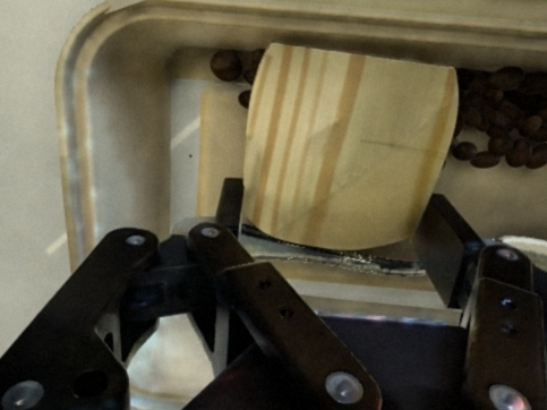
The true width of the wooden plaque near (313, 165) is 6.4 cm.
